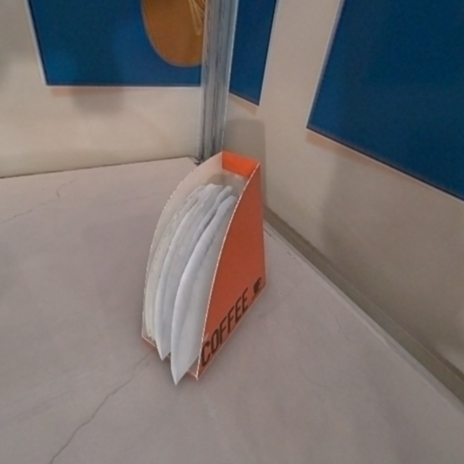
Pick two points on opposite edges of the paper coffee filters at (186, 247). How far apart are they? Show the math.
True size ≈ 13.0 cm
Edge pixels: (156, 341), (206, 186)
Size in the image = √((206 - 156)² + (341 - 186)²) = 163 px
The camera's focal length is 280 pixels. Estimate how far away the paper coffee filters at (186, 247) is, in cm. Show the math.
Depth = focal length · true size / size in the image = 280 · 13.0 / 163 = 22.3 cm
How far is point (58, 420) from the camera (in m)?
0.193
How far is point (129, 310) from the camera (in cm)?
26.9
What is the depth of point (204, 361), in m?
0.223
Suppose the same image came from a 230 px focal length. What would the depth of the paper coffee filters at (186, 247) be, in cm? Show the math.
Depth = focal length · true size / size in the image = 230 · 13.0 / 163 = 18.3 cm
